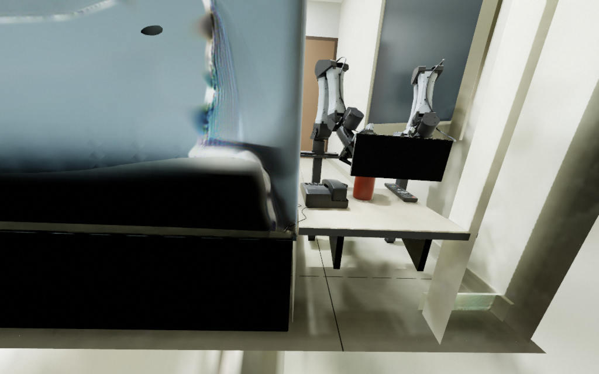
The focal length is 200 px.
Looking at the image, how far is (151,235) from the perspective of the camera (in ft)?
1.67

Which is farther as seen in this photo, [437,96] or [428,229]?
[437,96]

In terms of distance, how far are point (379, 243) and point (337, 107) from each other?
0.80 metres

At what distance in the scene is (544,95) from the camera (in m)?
0.61

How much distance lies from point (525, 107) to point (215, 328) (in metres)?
1.24

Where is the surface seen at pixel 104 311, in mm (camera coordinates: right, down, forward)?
(-570, 365, 576)

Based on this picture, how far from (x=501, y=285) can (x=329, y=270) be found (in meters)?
0.62

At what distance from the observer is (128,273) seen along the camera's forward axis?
1.772ft

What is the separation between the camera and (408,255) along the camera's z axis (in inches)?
41.19

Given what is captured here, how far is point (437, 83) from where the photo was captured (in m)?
1.05

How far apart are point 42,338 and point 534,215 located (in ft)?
5.02

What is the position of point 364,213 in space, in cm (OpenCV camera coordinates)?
(20.1, 8.2, 60.9)

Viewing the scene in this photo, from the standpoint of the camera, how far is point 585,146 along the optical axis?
20.68 inches

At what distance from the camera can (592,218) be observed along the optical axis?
50.7 cm

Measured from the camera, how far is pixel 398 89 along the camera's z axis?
4.759 ft

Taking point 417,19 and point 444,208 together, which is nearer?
point 444,208

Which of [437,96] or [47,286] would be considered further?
[437,96]
